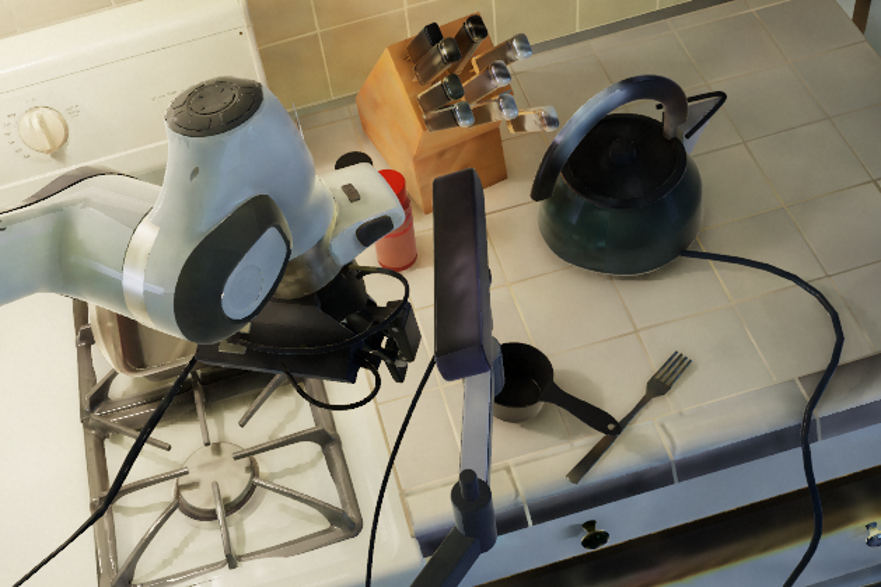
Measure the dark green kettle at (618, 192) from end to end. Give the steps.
Actual size ≈ 22.1 cm
Endpoints: (603, 274), (641, 75)
Apparent size = sqrt((641 - 603)^2 + (274 - 75)^2) = 203 px
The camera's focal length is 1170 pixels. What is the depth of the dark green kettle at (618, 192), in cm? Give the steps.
Depth = focal length * actual size / apparent size = 1170 * 22.1 / 203 = 127.4 cm
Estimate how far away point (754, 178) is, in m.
1.35
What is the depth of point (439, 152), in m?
1.33
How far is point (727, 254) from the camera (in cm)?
128.8
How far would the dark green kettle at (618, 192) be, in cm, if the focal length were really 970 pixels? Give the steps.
Depth = focal length * actual size / apparent size = 970 * 22.1 / 203 = 105.6 cm
